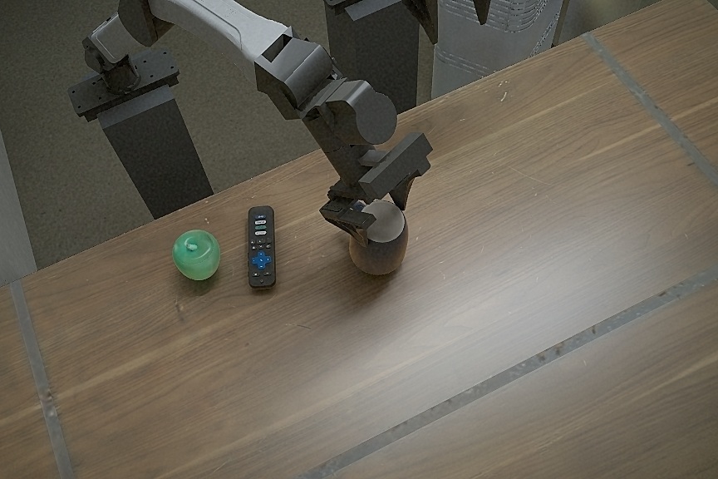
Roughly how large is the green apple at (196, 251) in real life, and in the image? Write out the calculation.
Actual size ~ 7.6 cm
Edges: (196, 229), (196, 280)
Size in the image = 280 - 229 = 51 px
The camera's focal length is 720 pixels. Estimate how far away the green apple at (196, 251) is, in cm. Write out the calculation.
Distance from the camera = focal length * actual size / size in the image = 720 * 7.6 / 51 = 107.3 cm
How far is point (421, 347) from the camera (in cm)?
100.7
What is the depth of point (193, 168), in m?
1.471
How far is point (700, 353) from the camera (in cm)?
95.4
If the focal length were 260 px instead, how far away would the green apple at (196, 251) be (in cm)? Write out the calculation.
Distance from the camera = focal length * actual size / size in the image = 260 * 7.6 / 51 = 38.7 cm
